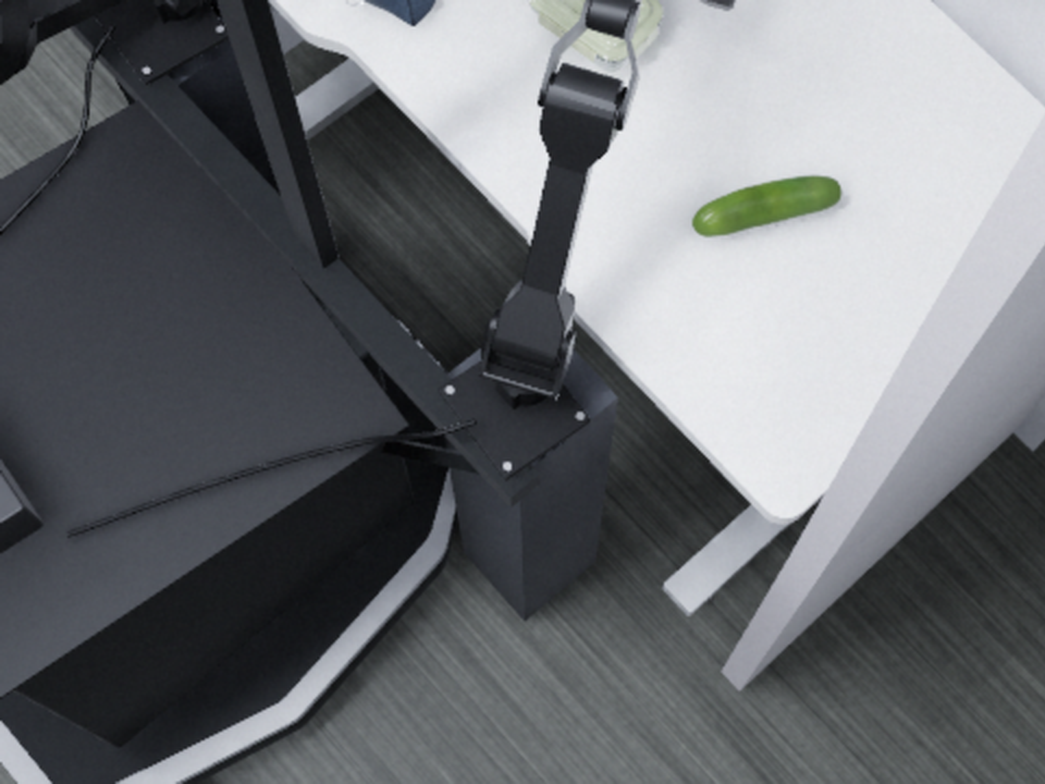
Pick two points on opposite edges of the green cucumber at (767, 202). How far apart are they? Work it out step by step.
Real span: about 17.3 cm
Edges: (692, 222), (839, 185)
Apparent span = sqrt((839 - 692)^2 + (222 - 185)^2) = 152 px
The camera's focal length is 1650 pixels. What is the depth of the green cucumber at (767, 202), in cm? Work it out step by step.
Distance = focal length * real span / apparent span = 1650 * 17.3 / 152 = 187.8 cm
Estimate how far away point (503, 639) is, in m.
2.439
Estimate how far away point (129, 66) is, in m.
1.847
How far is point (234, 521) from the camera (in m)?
1.708
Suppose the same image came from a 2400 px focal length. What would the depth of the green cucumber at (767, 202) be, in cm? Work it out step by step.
Distance = focal length * real span / apparent span = 2400 * 17.3 / 152 = 273.2 cm
